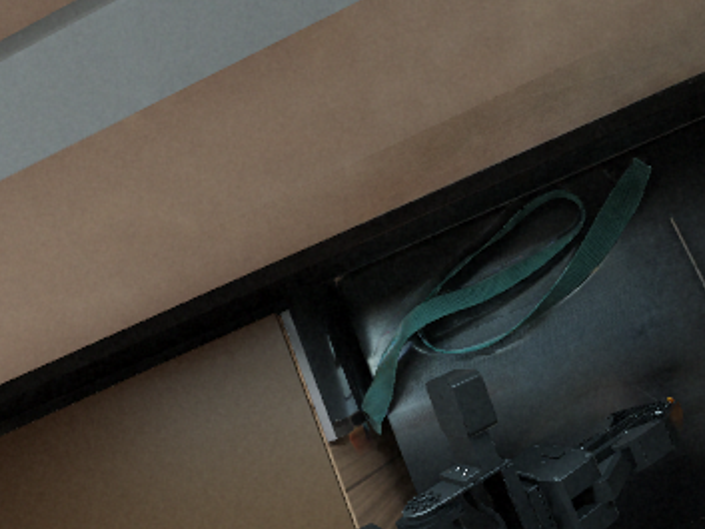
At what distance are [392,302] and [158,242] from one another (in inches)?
12.36

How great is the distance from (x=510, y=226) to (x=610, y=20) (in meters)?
0.311

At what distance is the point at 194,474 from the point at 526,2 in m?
0.548

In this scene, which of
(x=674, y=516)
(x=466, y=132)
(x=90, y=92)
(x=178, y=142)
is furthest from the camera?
(x=674, y=516)

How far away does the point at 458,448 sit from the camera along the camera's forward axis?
502mm

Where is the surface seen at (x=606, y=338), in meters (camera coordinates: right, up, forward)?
(0.282, -0.082, 0.705)

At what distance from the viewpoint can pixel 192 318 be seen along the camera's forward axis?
28.75 inches

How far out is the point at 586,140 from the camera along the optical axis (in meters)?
0.648

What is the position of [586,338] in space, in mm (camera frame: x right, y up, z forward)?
(262, -83, 710)

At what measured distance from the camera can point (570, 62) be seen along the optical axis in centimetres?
50.2

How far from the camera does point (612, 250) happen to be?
0.718 meters

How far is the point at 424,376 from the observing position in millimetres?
751

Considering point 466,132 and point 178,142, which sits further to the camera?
point 466,132

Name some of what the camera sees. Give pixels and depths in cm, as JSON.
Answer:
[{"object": "green webbing belt", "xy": [588, 254], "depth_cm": 71.0}]

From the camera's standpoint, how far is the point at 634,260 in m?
0.710

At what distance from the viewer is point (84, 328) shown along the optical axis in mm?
696

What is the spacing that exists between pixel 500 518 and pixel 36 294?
0.423 m

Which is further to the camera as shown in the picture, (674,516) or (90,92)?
(674,516)
